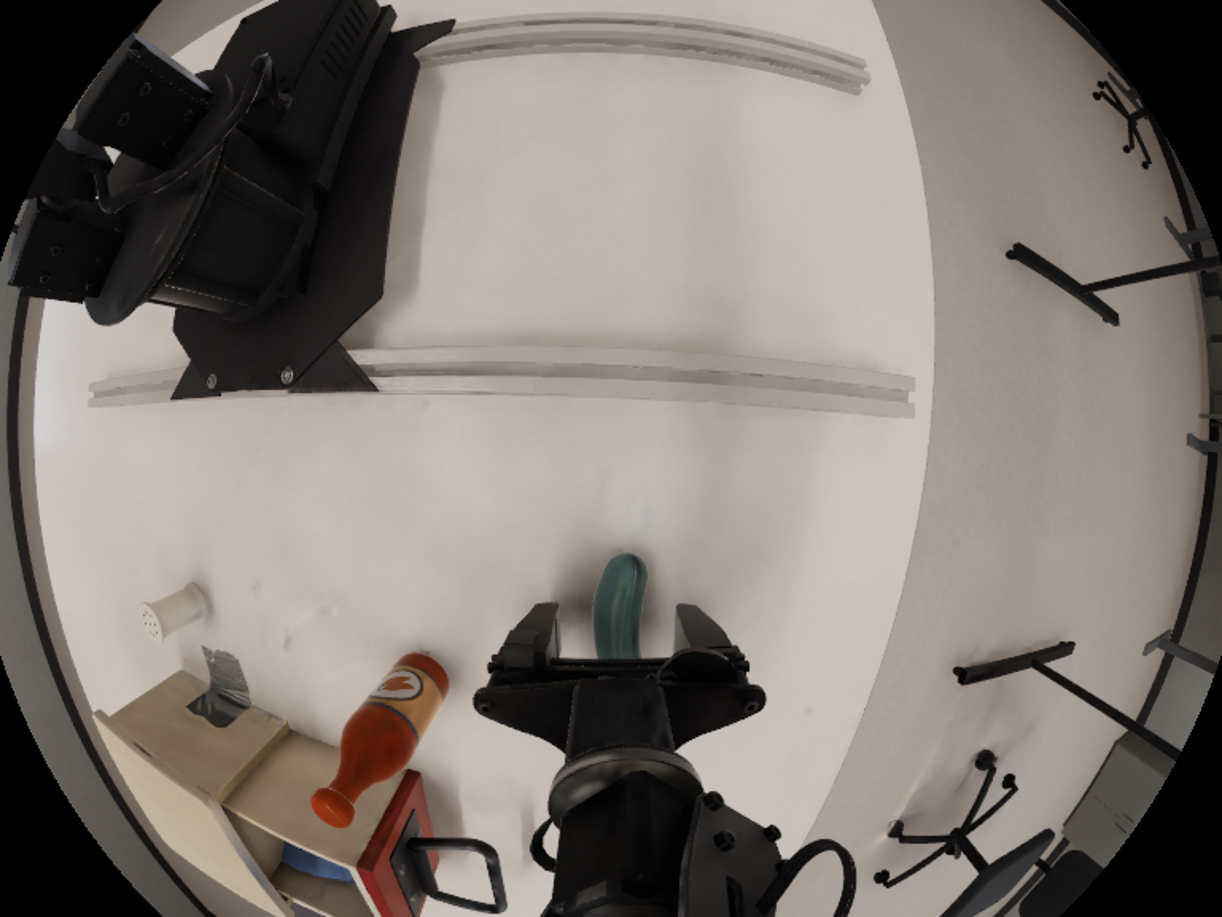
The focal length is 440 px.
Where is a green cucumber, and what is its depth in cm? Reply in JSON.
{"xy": [627, 586], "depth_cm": 18.3}
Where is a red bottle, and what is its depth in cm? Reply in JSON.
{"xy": [371, 726], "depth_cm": 14.1}
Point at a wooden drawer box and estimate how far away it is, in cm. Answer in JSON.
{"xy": [218, 752], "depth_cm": 15.6}
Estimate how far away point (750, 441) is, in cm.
20.0
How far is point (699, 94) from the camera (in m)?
0.184
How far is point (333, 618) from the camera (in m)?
0.208
